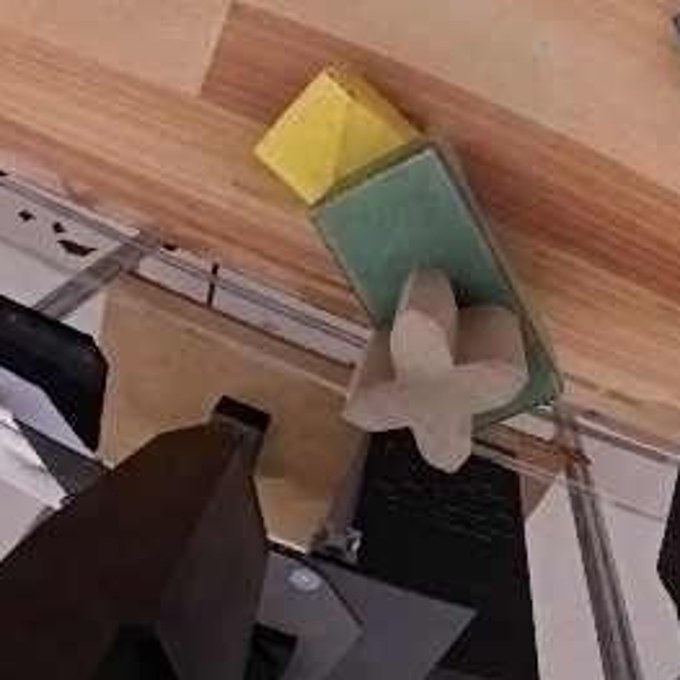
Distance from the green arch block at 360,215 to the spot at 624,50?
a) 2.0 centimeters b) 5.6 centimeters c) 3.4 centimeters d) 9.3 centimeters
d
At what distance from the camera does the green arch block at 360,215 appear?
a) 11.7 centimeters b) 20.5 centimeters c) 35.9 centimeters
a
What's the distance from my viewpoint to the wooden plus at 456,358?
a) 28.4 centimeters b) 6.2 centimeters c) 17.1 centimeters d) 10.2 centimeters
d
